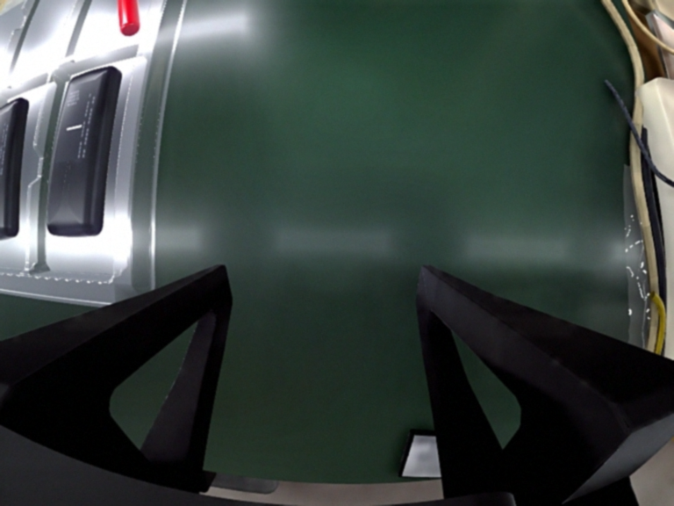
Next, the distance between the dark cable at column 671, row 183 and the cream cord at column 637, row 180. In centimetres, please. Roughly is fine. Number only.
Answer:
3
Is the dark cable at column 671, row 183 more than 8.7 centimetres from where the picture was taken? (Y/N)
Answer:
Y
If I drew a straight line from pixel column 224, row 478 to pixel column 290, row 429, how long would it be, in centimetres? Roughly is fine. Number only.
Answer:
78
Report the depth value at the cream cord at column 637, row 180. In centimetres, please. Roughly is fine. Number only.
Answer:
16
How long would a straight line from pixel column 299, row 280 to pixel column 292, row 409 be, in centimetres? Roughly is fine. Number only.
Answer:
7
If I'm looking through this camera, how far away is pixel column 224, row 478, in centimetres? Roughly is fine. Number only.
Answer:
72
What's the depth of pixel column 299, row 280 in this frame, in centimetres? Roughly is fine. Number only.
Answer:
17
